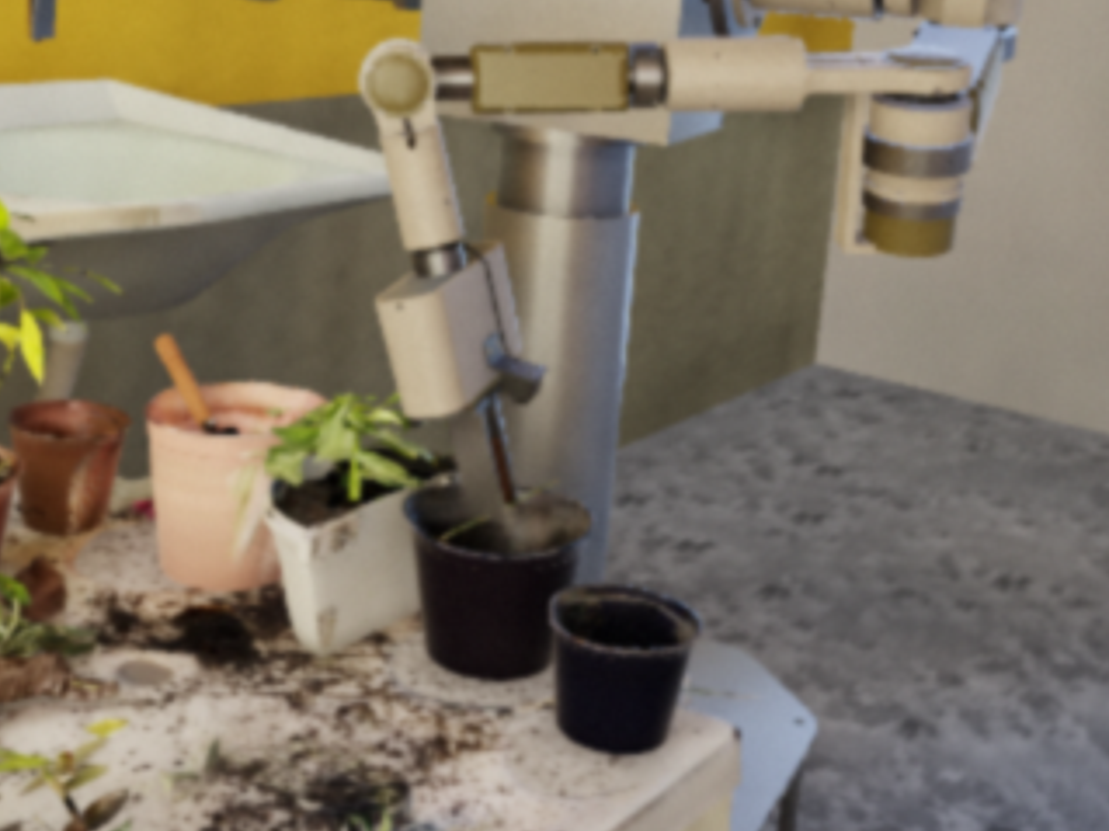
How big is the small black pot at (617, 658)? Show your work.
Real size ≈ 12.0 cm
Edges: (625, 584), (625, 754)
Apparent size = 754 − 584 = 170 px
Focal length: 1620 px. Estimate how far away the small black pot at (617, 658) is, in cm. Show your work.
Depth = focal length × real size / apparent size = 1620 × 12.0 / 170 = 114.4 cm
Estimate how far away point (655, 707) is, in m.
1.070
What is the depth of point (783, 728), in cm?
178.6
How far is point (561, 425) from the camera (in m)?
1.626
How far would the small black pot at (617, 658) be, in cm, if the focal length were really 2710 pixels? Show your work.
Depth = focal length × real size / apparent size = 2710 × 12.0 / 170 = 191.3 cm
